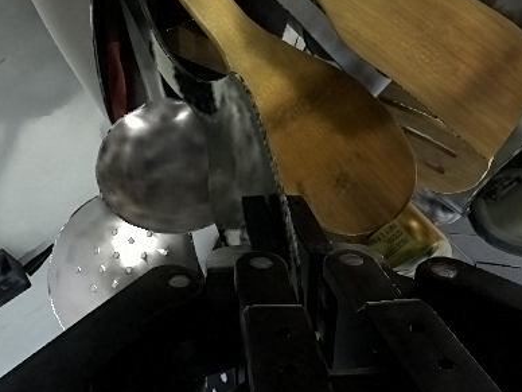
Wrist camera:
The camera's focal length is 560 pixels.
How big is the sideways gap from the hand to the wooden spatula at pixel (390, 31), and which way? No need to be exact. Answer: Roughly 6cm to the right for the wooden spatula.
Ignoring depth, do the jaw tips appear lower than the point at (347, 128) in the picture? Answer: Yes.
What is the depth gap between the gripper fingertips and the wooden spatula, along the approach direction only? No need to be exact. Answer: 7cm forward.
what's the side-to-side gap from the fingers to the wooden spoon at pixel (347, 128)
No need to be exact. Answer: 5cm to the right or so.
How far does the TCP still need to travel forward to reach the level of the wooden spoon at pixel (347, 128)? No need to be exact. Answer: Roughly 8cm ahead of the tips.
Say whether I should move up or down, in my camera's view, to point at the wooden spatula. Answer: In the picture, up.
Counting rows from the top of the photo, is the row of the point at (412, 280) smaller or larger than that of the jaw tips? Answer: The row number is larger for the point at (412, 280).
